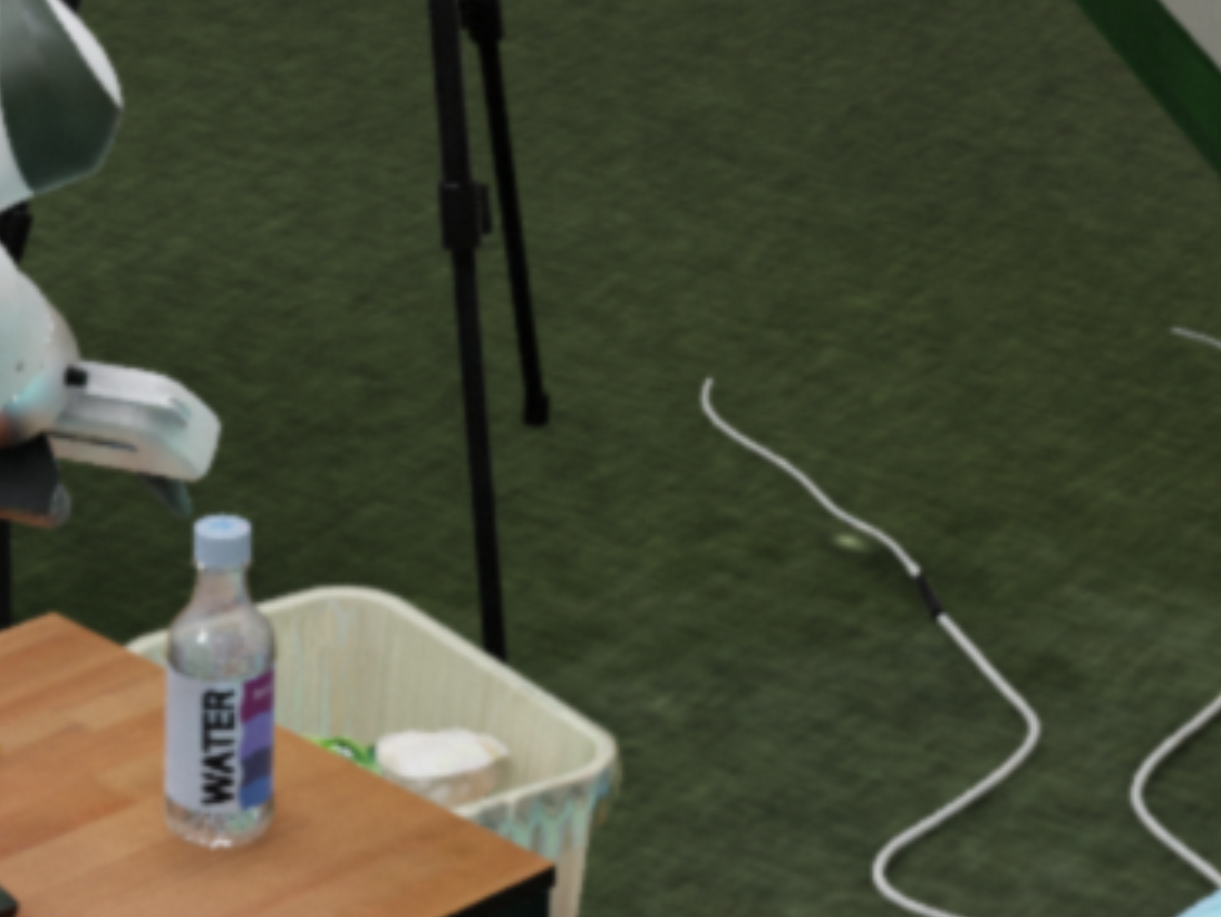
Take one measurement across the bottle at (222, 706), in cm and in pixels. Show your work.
Physical size ~ 6.2 cm
Edge pixels: (168, 706), (274, 706)
Size in pixels = 274 - 168 = 106 px
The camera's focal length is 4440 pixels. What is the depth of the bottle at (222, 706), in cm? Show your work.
Distance = focal length * physical size / size in pixels = 4440 * 6.2 / 106 = 259.7 cm
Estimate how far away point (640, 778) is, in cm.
371.4
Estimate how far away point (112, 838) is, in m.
2.646
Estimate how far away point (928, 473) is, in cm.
430.3
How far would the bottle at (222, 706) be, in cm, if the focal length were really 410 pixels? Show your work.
Distance = focal length * physical size / size in pixels = 410 * 6.2 / 106 = 24.0 cm
